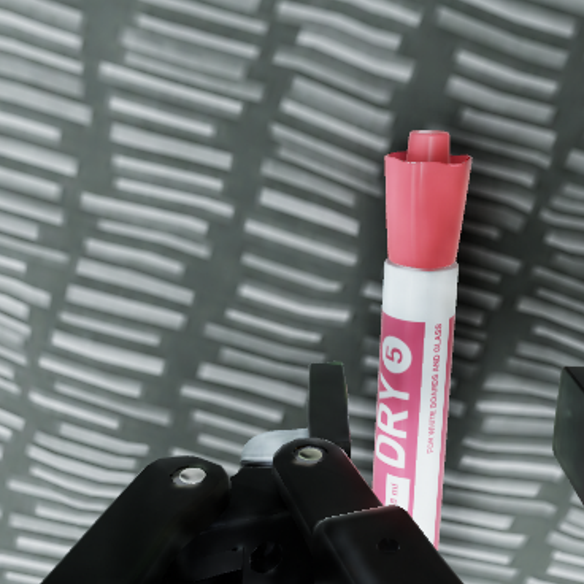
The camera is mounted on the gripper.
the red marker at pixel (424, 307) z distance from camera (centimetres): 16.6
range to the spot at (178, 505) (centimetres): 10.8
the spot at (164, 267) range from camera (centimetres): 18.2
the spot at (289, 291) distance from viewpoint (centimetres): 18.4
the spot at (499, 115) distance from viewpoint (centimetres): 17.0
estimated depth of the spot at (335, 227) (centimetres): 17.9
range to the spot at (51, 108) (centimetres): 17.1
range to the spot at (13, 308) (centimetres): 18.5
